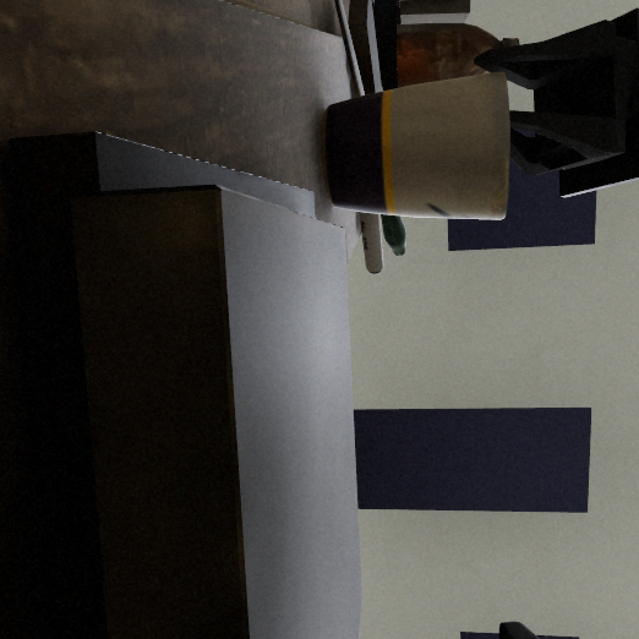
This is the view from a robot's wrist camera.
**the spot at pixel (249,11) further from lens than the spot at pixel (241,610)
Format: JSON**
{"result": true}

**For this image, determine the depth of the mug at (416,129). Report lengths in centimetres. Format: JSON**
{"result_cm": 39}

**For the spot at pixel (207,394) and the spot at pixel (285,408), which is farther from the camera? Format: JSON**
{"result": "spot at pixel (285,408)"}

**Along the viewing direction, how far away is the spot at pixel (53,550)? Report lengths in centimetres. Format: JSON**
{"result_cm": 12}

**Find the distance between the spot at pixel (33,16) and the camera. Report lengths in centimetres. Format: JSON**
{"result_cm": 12}

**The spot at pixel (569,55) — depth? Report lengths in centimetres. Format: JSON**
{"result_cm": 40}

